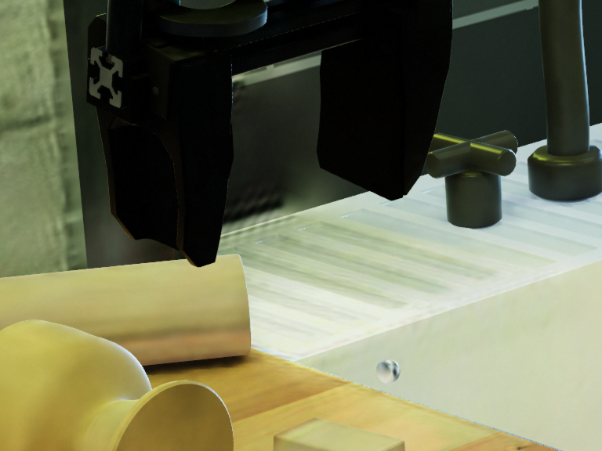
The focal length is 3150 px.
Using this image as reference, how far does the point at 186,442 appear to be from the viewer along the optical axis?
75.8cm

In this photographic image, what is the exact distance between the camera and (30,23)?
2.996 feet

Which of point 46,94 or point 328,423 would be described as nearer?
point 328,423

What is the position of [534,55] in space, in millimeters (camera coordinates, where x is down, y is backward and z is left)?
(-59, -1096, -81)

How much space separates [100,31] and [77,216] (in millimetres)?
286

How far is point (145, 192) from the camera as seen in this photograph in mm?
677

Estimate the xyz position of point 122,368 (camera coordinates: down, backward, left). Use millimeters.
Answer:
(35, -775, 44)

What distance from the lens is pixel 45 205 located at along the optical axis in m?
0.929

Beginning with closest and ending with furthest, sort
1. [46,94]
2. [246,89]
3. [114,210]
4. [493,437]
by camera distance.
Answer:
[114,210] < [493,437] < [46,94] < [246,89]

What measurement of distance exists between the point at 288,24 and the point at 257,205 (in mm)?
357

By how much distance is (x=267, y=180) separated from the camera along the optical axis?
1028 millimetres

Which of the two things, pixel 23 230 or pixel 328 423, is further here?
pixel 23 230

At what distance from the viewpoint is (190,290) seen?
88.1 centimetres

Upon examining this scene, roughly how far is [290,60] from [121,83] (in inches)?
15.01

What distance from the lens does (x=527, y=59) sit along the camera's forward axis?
1.094m

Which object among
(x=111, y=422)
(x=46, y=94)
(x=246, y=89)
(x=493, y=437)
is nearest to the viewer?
(x=111, y=422)

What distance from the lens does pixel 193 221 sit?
66.0 centimetres

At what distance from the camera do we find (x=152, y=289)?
2.890 ft

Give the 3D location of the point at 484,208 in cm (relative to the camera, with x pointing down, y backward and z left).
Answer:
(-0.5, -100.4, -5.8)

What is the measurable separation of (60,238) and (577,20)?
0.195 m

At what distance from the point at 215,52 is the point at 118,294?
238mm

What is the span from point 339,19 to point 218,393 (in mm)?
206
